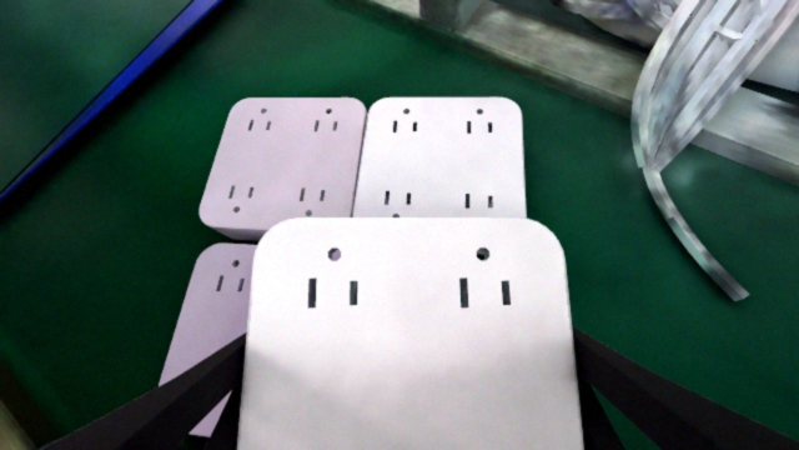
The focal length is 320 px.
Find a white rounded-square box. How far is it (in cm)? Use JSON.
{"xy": [244, 201], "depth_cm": 18.9}
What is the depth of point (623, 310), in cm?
17.0
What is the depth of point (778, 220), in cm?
17.7
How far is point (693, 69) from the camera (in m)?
0.17
